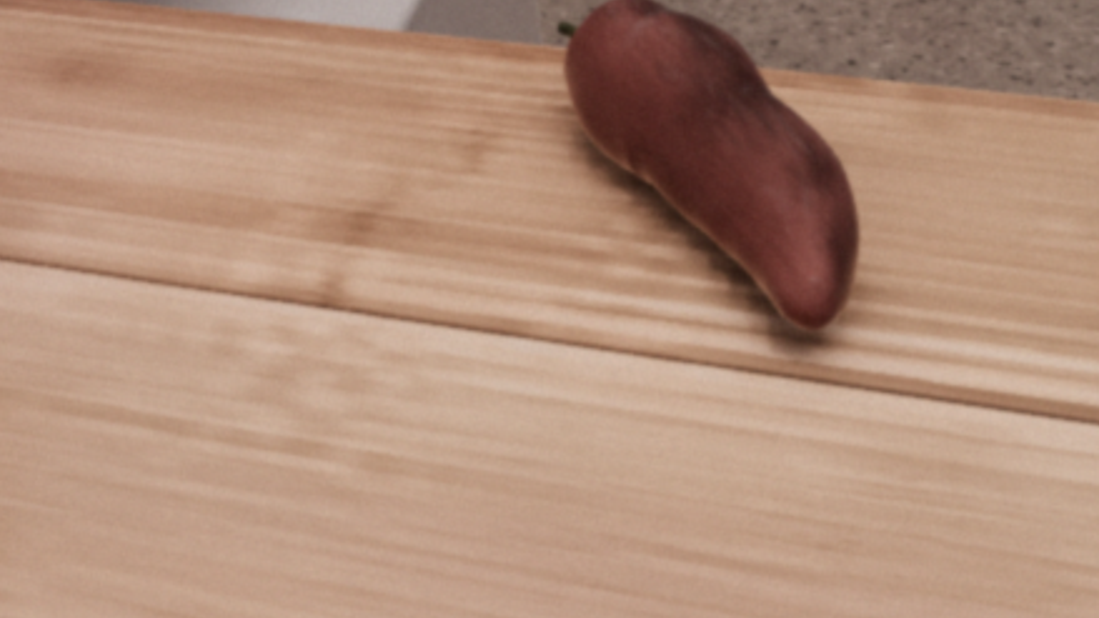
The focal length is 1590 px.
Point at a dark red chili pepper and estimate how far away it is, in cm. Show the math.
Pixel: (684, 118)
Edges: (669, 202), (770, 91)
Size in the image = sqrt((770 - 669)^2 + (202 - 91)^2) = 150 px
Actual size: about 4.0 cm
Depth = focal length * actual size / size in the image = 1590 * 4.0 / 150 = 42.4 cm
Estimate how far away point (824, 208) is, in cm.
37.8
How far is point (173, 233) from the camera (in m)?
0.44
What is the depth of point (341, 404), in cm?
37.5
